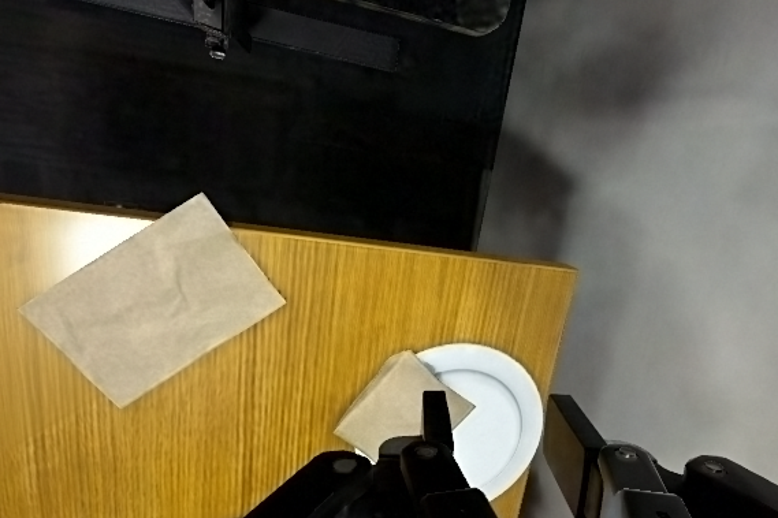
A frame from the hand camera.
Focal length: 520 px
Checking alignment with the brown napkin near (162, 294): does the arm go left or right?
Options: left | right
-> left
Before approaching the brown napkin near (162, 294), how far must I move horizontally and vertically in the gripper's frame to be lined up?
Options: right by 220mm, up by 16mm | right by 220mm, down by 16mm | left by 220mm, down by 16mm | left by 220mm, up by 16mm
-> left by 220mm, down by 16mm
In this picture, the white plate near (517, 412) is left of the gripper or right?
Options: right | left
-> right
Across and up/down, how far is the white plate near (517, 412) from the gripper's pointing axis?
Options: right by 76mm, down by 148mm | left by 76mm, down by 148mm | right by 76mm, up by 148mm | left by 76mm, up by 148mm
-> right by 76mm, down by 148mm
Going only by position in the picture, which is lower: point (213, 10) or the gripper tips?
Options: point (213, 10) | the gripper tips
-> the gripper tips
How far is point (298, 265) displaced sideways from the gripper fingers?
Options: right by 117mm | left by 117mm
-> left by 117mm
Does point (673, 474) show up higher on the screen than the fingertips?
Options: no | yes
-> no
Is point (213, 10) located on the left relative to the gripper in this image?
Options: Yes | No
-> Yes
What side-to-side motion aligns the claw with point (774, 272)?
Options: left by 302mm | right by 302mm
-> right by 302mm
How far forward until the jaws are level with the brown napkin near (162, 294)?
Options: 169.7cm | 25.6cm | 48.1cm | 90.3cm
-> 25.6cm
